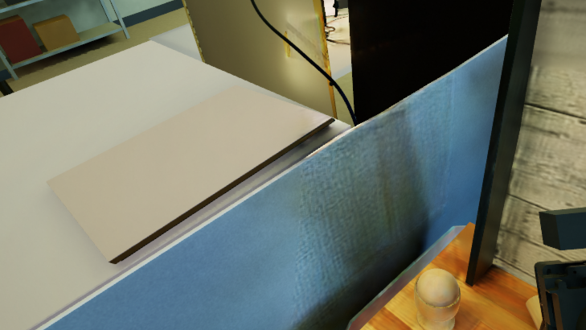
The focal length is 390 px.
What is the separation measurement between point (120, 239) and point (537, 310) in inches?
16.99

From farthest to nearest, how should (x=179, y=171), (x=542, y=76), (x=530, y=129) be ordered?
(x=179, y=171) > (x=530, y=129) > (x=542, y=76)

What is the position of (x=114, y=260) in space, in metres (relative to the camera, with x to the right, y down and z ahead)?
(-0.168, 0.090, 0.370)

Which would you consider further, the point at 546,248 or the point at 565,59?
the point at 546,248

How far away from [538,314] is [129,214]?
43.9 cm

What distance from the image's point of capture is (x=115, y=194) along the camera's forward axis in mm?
451

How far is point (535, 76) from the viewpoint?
1.101 ft

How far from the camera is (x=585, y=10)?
28.5cm

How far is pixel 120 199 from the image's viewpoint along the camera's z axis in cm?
44.2

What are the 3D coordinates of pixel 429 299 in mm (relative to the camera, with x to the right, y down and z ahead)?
(140, 138, 402)

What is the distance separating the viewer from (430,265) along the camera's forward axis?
0.51 m

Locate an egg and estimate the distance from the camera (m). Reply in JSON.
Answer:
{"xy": [439, 291], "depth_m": 0.397}

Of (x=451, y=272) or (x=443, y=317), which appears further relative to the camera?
(x=451, y=272)

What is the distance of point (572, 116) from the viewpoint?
32.9 cm

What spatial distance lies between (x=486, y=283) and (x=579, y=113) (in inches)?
9.41

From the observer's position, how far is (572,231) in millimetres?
273

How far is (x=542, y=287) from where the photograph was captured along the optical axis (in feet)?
1.06

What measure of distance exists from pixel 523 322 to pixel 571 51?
0.29 m
